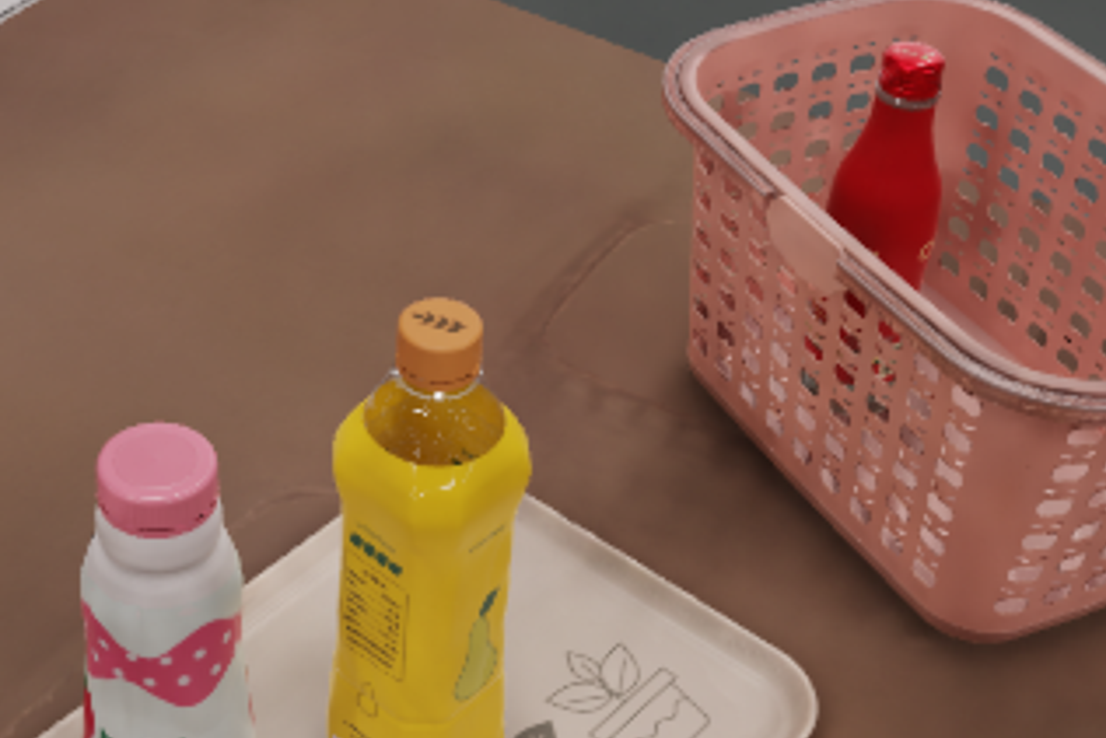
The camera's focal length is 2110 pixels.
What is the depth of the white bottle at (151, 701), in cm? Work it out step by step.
Physical size: about 5.8 cm
Edges: (84, 707), (248, 694)
Size in the image = sqrt((248 - 84)^2 + (707 - 694)^2) = 165 px
Distance from the camera = focal length * physical size / size in the image = 2110 * 5.8 / 165 = 74.2 cm
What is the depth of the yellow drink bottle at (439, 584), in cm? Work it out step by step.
Physical size: about 6.3 cm
Edges: (340, 582), (510, 587)
Size in the image = sqrt((510 - 340)^2 + (587 - 582)^2) = 170 px
Distance from the camera = focal length * physical size / size in the image = 2110 * 6.3 / 170 = 78.2 cm
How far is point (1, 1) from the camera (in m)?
1.333
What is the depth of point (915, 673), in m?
0.888
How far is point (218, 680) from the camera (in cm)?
72.8
